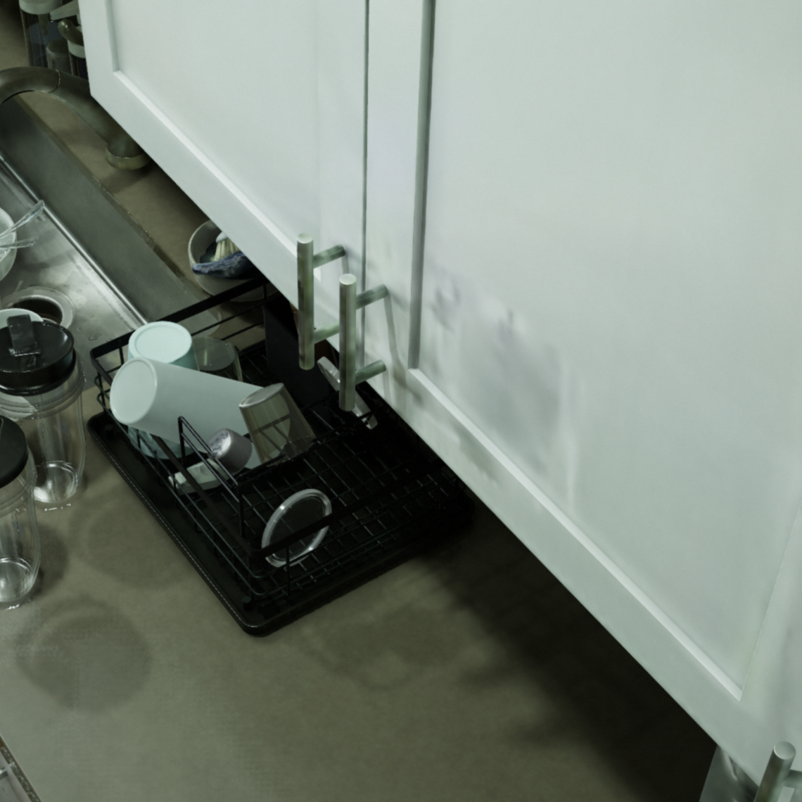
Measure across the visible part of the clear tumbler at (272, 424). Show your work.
True size ≈ 5.3 cm
Edge pixels: (250, 436), (300, 411)
Size in the image = sqrt((300 - 250)^2 + (436 - 411)^2) = 56 px
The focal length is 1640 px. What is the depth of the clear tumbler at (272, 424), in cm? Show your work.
Depth = focal length * true size / size in the image = 1640 * 5.3 / 56 = 155.2 cm
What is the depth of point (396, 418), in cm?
178.8
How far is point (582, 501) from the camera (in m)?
1.081
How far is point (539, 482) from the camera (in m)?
1.119
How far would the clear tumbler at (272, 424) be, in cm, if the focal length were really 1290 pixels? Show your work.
Depth = focal length * true size / size in the image = 1290 * 5.3 / 56 = 122.1 cm
